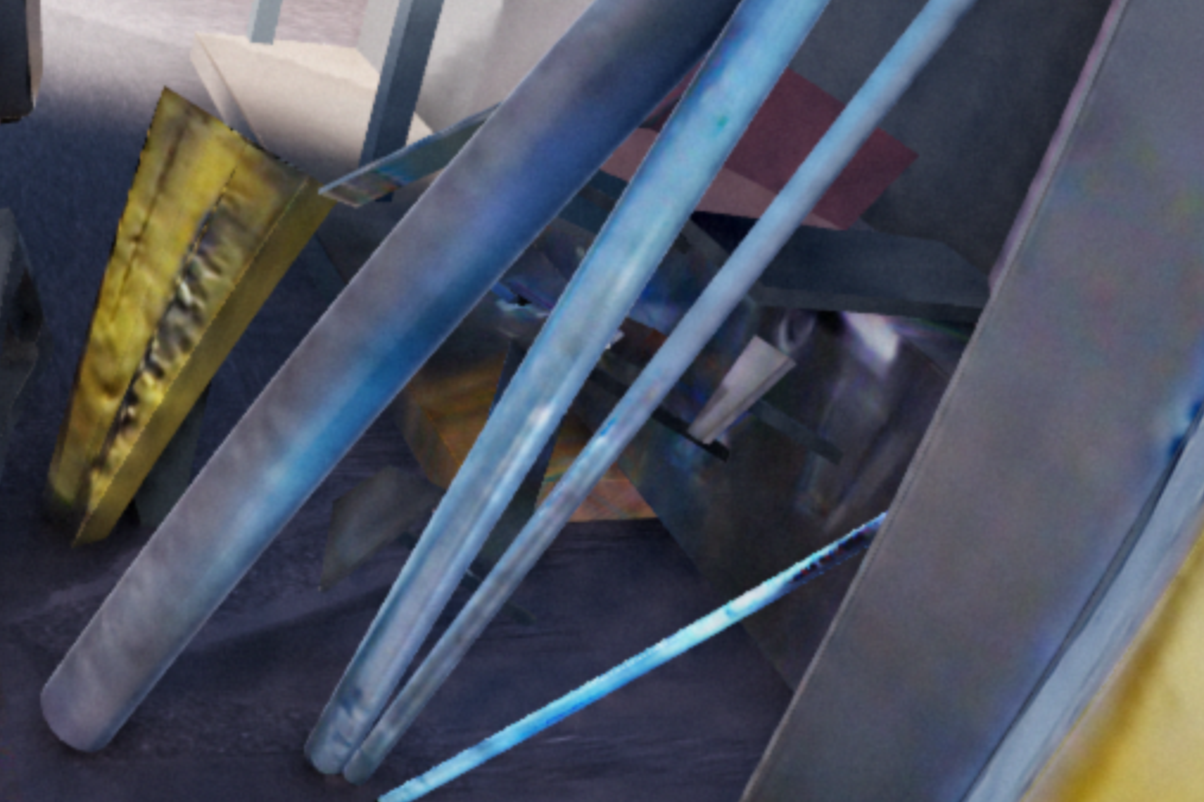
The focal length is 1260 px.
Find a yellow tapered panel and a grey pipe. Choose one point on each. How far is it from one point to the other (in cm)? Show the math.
Yellow tapered panel: at (153, 373), depth ≈ 78.0 cm
Grey pipe: at (580, 81), depth ≈ 47.5 cm
Gap in the image plane ≈ 30.1 cm
Depth gap = 78.0 - 47.5 = 30.5 cm
Total distance = sqrt(gap in the image plane^2 + depth gap^2) = sqrt(30.1^2 + 30.5^2) = 42.9 cm
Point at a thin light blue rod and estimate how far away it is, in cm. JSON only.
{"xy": [611, 677], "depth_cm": 65.9}
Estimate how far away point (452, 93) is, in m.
1.546
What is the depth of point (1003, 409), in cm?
42.0
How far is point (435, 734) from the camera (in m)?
0.782
